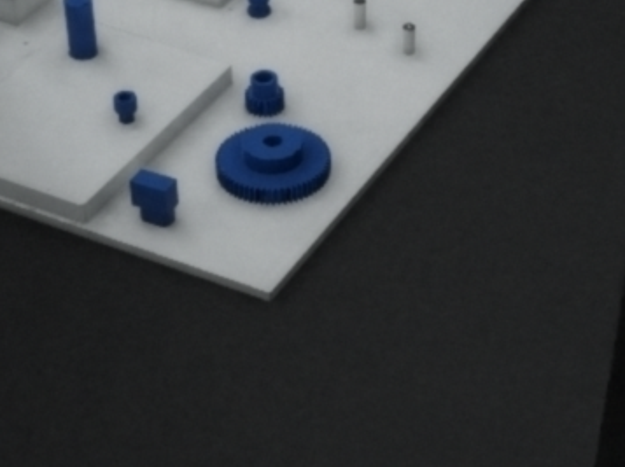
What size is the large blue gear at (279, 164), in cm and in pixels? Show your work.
Real size ≈ 6.2 cm
Opposite edges: (215, 164), (330, 164)
Size in pixels = 330 − 215 = 115 px
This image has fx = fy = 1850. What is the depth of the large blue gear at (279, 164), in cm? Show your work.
Depth = focal length × real size / size in pixels = 1850 × 6.2 / 115 = 99.7 cm
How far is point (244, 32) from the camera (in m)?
1.12
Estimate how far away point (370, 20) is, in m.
1.14
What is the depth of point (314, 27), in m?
1.13
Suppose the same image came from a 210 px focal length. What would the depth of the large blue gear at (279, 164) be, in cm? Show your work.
Depth = focal length × real size / size in pixels = 210 × 6.2 / 115 = 11.3 cm
